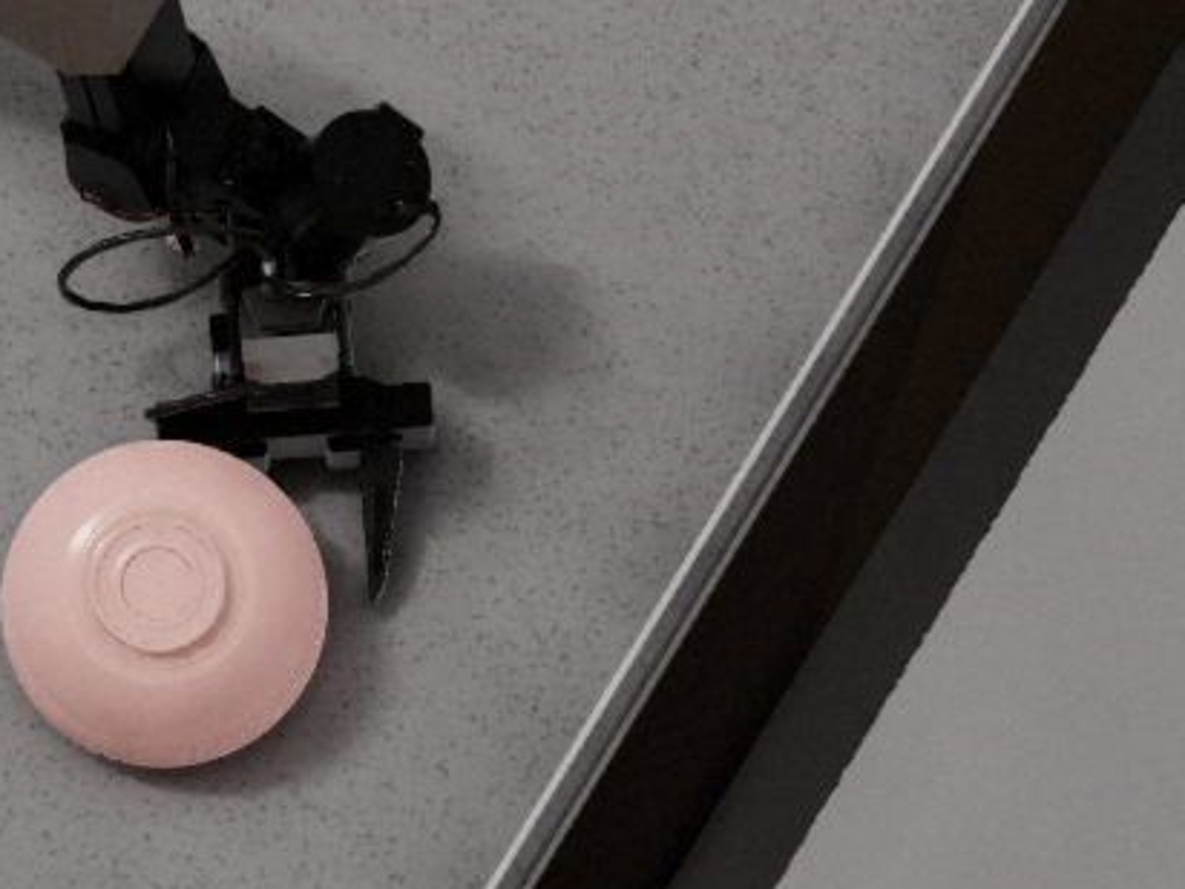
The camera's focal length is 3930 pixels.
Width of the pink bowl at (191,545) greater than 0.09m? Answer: Yes.
